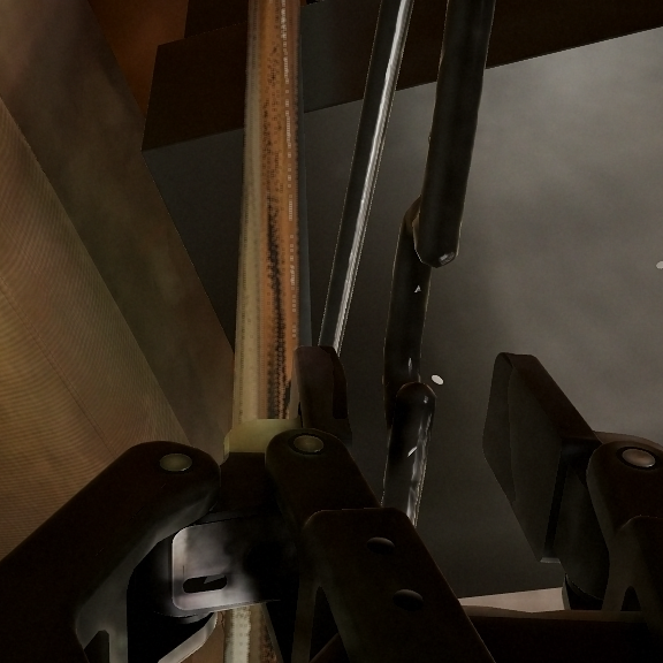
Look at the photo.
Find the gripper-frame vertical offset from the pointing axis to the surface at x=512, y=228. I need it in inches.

2.2 in down

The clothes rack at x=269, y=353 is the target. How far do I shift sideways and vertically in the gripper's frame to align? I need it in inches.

1.0 in to the left and 1.3 in down

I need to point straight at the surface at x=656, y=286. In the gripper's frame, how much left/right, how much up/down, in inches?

8.2 in to the right and 3.7 in down

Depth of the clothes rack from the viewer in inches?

~10.9 in

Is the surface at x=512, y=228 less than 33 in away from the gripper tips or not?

Yes

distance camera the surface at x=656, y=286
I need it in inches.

~20.6 in

